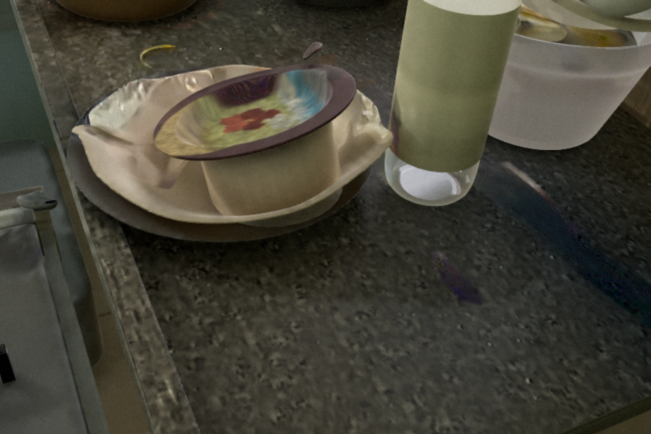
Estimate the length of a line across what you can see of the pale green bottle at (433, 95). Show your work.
True size ≈ 7.8 cm
Endpoints: (394, 89), (495, 106)
Size in the image = √((495 − 394)² + (106 − 89)²) = 102 px
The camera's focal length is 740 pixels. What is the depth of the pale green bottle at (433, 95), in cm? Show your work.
Depth = focal length × true size ÷ size in the image = 740 × 7.8 ÷ 102 = 56.6 cm
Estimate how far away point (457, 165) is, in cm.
58.3
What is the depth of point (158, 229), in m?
0.530
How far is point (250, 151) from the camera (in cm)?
50.6
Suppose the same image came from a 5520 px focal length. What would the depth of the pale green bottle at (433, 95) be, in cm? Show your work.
Depth = focal length × true size ÷ size in the image = 5520 × 7.8 ÷ 102 = 422.1 cm
